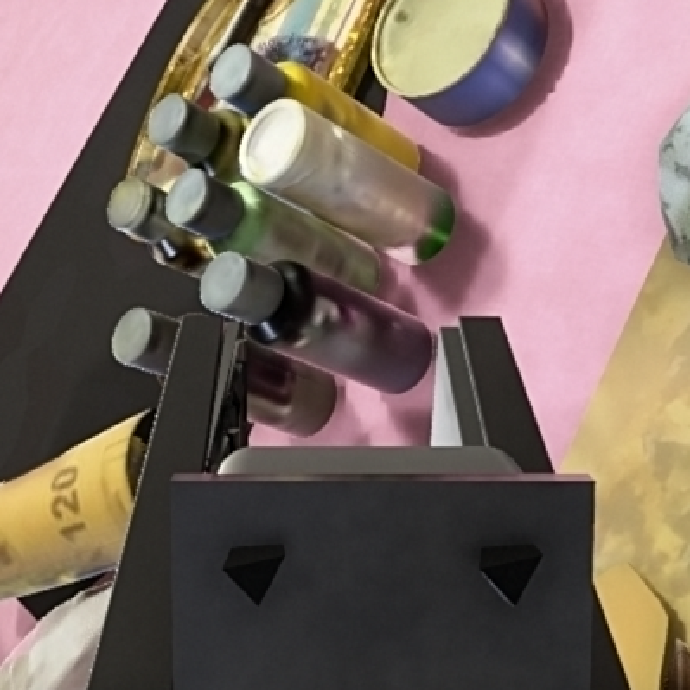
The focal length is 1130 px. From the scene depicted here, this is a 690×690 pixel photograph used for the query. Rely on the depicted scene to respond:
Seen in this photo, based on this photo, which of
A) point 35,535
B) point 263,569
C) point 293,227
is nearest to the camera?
point 263,569

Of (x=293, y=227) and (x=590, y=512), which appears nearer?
(x=590, y=512)

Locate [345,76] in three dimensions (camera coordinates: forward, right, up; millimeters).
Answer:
(494, 0, 118)

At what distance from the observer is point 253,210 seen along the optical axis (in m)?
0.411

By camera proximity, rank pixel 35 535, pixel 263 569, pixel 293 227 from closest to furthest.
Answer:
pixel 263 569
pixel 293 227
pixel 35 535

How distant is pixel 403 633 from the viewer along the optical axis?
0.074m

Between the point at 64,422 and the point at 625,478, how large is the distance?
31.2 cm

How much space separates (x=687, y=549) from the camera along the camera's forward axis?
34.9 cm

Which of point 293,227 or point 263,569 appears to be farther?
point 293,227

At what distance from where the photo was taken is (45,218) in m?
0.645

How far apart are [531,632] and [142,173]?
0.532 metres

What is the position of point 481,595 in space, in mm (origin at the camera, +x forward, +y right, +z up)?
(73, 9, -16)

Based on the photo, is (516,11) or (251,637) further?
(516,11)

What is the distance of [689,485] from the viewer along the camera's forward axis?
355mm

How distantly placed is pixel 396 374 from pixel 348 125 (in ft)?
0.318

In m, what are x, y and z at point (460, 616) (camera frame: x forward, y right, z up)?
(0.074, 0.007, -0.017)

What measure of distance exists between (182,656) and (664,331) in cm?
32.3

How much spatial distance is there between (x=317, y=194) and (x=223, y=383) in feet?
0.821

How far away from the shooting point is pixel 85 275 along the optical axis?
60.2 centimetres

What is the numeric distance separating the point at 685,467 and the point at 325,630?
0.996ft

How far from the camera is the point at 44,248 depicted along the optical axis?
0.637 m

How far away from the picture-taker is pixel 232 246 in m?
0.413

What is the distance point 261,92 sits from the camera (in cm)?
40.8
